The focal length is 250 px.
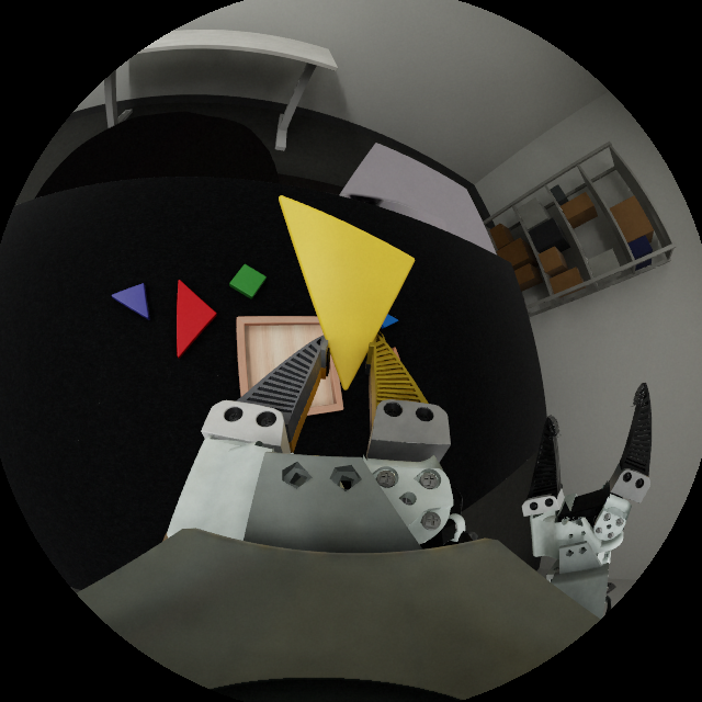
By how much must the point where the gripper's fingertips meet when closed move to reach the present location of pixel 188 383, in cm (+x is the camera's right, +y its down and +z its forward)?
(-18.8, 3.4, 11.5)

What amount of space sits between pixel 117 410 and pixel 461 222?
3.551ft

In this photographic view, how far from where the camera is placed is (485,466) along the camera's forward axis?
16.88 inches

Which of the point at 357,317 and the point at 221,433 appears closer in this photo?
the point at 221,433

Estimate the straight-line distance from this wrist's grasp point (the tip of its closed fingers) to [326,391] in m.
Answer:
0.196

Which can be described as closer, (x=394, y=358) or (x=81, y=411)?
(x=394, y=358)

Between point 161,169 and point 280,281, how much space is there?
0.560 meters

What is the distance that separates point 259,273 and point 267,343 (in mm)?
93

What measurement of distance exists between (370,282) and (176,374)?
248 mm

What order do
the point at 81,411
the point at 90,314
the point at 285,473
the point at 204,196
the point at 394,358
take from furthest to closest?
1. the point at 204,196
2. the point at 90,314
3. the point at 81,411
4. the point at 394,358
5. the point at 285,473

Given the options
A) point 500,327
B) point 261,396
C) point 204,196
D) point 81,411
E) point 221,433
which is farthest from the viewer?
point 500,327

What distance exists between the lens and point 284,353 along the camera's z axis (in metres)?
0.298

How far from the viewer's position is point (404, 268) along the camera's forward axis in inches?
4.17

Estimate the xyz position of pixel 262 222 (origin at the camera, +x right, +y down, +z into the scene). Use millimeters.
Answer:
(-132, -192, 328)

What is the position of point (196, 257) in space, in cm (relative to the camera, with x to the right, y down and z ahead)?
(-20.1, -12.3, 27.2)

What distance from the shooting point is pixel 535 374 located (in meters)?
0.626

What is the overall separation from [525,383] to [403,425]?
0.693m

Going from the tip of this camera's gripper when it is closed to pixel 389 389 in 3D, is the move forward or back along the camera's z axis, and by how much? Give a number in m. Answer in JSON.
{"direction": "back", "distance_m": 0.035}

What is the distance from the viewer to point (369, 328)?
11.1 cm

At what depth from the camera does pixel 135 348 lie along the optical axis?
21.6 centimetres

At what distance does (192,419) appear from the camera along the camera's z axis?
234 millimetres

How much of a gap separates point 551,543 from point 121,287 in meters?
0.473

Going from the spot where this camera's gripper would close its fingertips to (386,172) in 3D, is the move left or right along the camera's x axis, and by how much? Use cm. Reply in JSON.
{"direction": "right", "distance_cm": 11.2}

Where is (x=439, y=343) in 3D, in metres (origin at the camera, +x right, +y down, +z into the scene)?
(0.158, -0.013, 0.433)

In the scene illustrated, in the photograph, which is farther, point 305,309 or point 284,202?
point 305,309

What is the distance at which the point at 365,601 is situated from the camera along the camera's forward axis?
0.012 metres

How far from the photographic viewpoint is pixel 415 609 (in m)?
0.011
